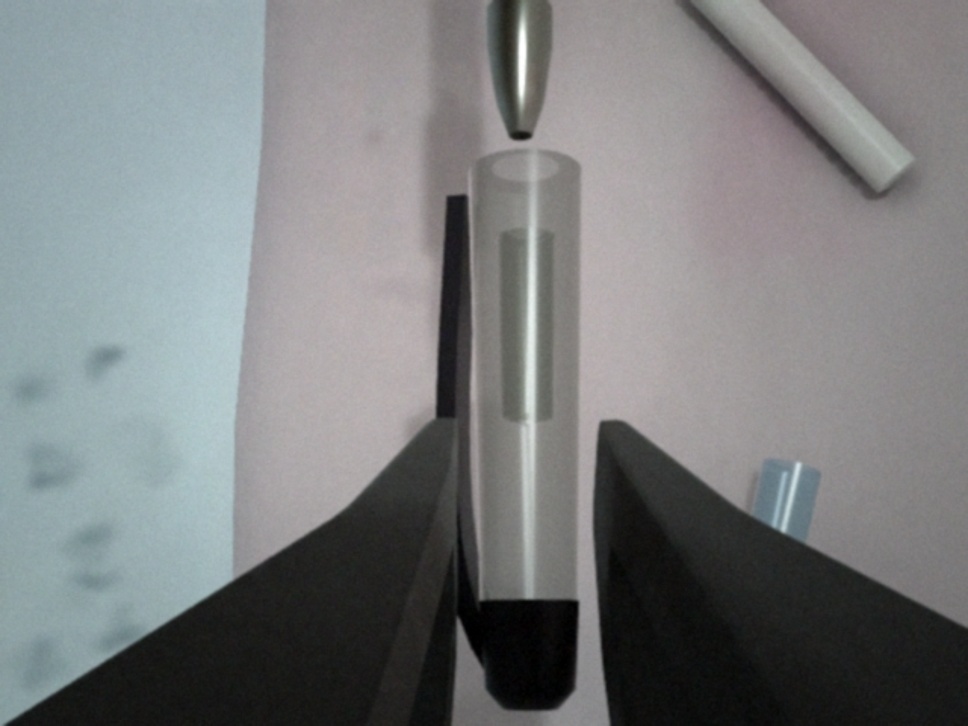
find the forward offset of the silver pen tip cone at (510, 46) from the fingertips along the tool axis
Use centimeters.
Close to 2.6cm.

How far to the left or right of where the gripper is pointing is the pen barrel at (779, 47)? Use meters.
Best guess: 0.050m right.

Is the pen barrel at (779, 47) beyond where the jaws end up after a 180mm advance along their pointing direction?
No

